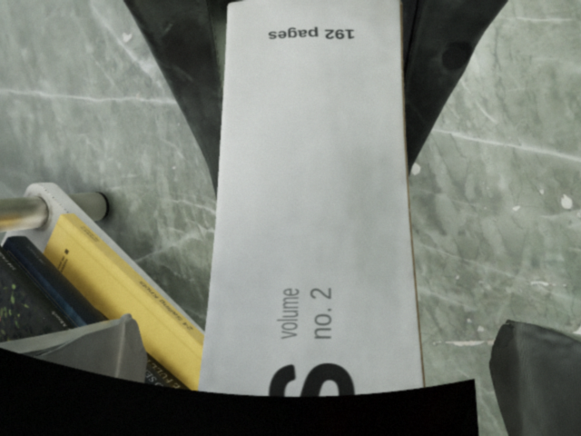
Verify: the surface at (308, 86) has smaller depth from the camera than the surface at (538, 183). (Y/N) Answer: Y
Camera distance of the surface at (124, 94) (inches)? Answer: Approx. 21.2 inches
depth of the surface at (479, 252)
Answer in inches. Answer: Approx. 16.3 inches
how far is it the surface at (479, 252) to the surface at (392, 127)
Answer in inches. Answer: Approx. 11.9 inches
i need the depth for the surface at (392, 127)
Answer in inches. Answer: Approx. 5.2 inches
